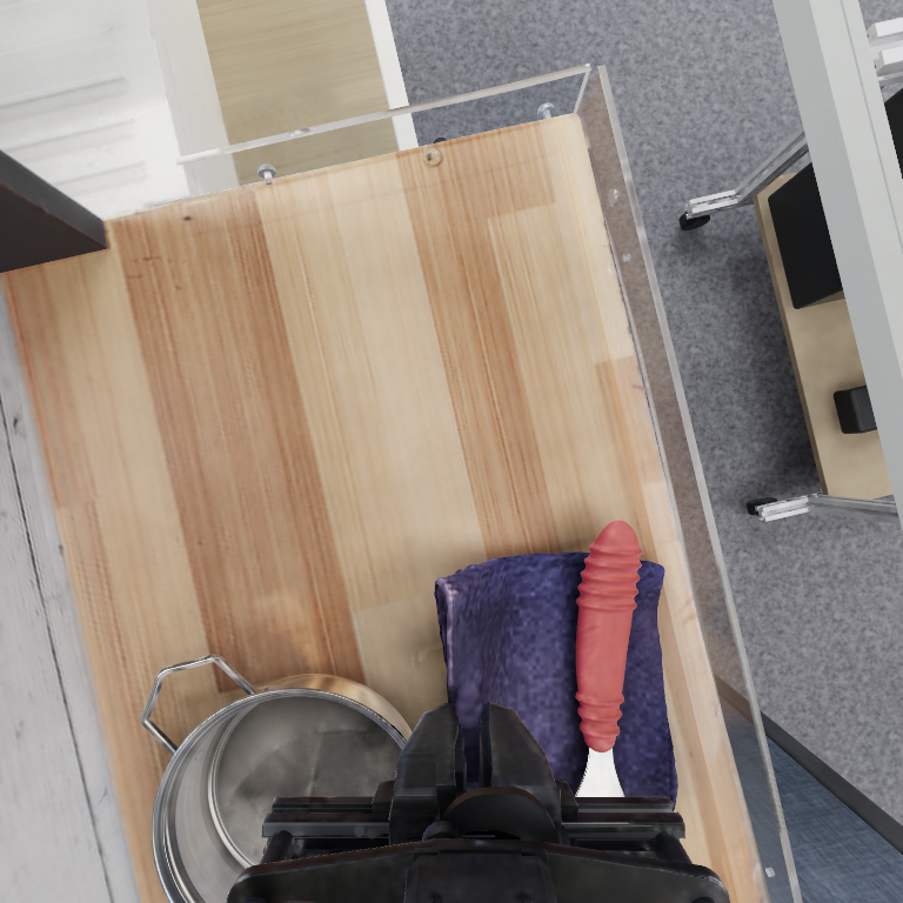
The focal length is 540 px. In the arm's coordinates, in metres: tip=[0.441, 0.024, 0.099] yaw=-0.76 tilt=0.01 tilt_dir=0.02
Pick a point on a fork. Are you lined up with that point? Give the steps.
Fork: at (610, 639)
Going straight down, the gripper lands at: (464, 677)
Offset right in the picture ≈ 0.054 m
Offset up in the picture ≈ 0.023 m
Picture right, in the arm's axes = (cos(yaw), sin(yaw)) = (cos(-0.76), sin(-0.76)) = (0.725, -0.689)
Picture up, in the arm's axes = (-sin(yaw), cos(yaw)) = (0.689, 0.725)
Move = offset right · picture right + offset up · picture up = 0.054 · (0.725, -0.689) + 0.023 · (0.689, 0.725) = (0.055, -0.021) m
New position = tip + move = (0.441, 0.024) + (0.055, -0.021) = (0.496, 0.003) m
Distance to move = √(0.055² + (-0.021)²) = 0.059 m
Lined up (within 0.02 m)? 0.059 ≥ 0.02, so no
